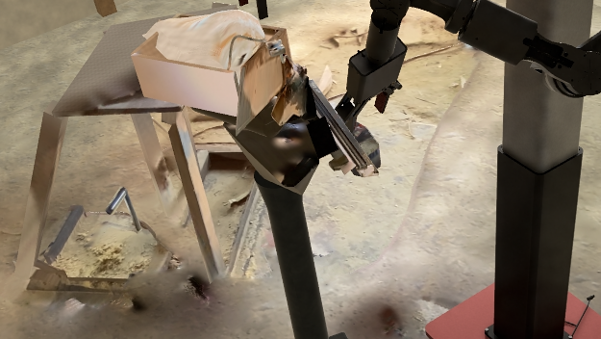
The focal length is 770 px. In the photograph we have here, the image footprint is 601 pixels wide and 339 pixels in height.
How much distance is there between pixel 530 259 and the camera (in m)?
2.085

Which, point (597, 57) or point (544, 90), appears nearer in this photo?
point (597, 57)

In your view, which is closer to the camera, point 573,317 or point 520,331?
point 520,331

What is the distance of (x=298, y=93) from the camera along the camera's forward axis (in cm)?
160.6

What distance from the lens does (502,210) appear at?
2.100 metres

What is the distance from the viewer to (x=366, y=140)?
1713mm

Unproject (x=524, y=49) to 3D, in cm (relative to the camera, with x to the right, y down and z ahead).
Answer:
(32.7, -17.5, 113.5)

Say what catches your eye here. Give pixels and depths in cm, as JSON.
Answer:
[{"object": "black rectangular block", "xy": [320, 132], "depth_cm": 161.6}]

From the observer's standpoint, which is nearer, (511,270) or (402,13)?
(402,13)

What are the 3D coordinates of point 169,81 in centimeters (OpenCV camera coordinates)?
(-26.0, -17.5, 153.3)

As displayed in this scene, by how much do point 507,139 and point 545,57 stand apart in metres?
0.806

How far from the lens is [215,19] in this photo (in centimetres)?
149.3

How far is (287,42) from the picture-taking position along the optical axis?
1.554 meters

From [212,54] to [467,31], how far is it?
0.533 metres

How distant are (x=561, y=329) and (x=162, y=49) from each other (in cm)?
151.1

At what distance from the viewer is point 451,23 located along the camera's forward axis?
1144 mm

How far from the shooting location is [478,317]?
2517 mm

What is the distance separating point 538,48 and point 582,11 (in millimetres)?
600
